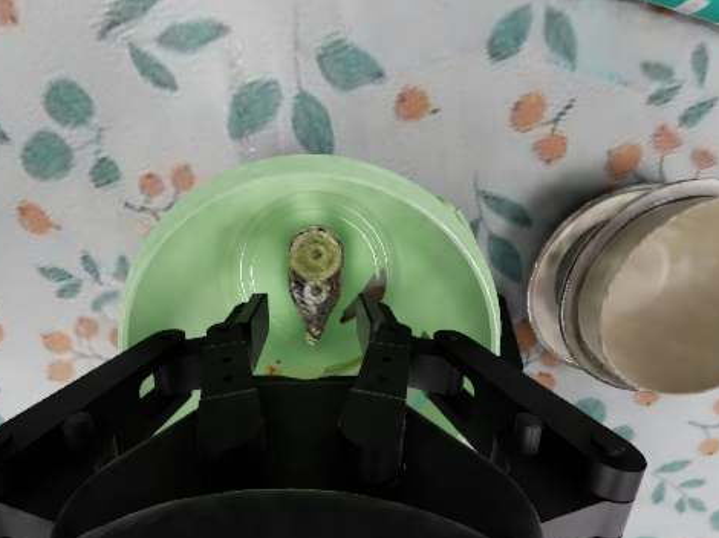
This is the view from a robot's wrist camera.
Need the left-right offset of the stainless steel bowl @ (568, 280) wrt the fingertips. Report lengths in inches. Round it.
6 inches to the right
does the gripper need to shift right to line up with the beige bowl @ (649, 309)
yes
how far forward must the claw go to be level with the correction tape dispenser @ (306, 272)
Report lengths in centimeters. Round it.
6 centimeters
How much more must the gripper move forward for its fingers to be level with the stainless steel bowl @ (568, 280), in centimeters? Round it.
3 centimeters
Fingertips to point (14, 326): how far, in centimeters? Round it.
24 centimeters
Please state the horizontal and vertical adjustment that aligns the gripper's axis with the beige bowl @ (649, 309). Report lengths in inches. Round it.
9 inches to the right; 1 inch down
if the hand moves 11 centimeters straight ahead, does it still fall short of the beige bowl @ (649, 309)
no
